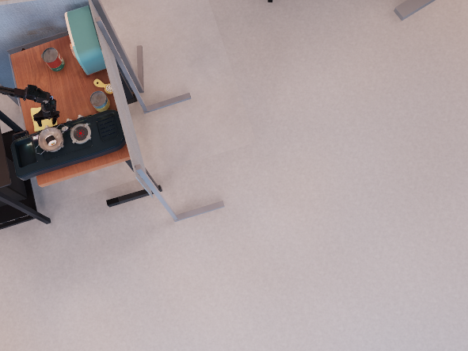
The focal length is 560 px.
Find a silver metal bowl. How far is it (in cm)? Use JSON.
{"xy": [43, 135], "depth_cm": 215.3}
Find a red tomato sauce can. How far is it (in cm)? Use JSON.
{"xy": [58, 63], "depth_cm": 223.7}
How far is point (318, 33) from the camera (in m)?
2.916
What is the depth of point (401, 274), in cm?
257.4
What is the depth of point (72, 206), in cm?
289.8
